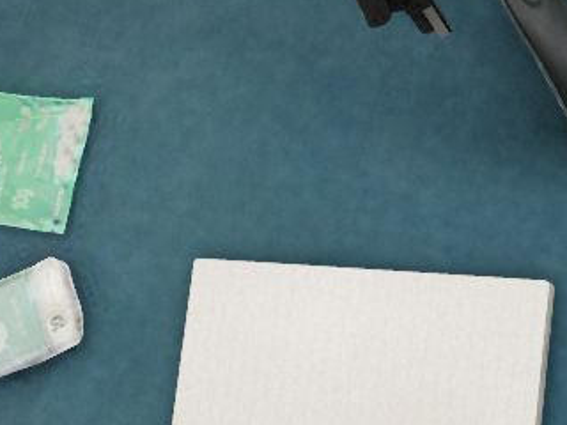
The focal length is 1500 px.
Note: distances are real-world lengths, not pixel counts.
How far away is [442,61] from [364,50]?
4.9 cm

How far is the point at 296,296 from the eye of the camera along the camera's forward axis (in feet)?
2.818

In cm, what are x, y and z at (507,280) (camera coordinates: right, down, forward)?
(12.1, 3.7, 81.7)

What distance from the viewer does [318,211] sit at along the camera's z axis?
87.9 centimetres

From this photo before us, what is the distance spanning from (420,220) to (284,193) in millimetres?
86

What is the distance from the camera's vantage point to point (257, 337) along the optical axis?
861 mm

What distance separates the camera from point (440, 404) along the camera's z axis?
81.1 cm

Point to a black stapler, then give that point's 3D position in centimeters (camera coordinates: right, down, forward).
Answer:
(566,54), at (14.9, -8.3, 80.3)

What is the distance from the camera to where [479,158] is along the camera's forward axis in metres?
0.852

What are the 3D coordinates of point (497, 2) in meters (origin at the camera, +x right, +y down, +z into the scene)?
(0.122, -0.120, 0.875)

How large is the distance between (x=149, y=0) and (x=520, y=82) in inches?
9.91

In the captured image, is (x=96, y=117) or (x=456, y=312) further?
(x=96, y=117)

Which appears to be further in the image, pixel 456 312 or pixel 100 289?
pixel 100 289

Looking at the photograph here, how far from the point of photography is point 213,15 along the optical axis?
0.943 metres

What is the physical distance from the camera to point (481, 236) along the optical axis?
839 mm

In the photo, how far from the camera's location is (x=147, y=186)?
3.038 feet

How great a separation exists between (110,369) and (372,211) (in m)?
0.185
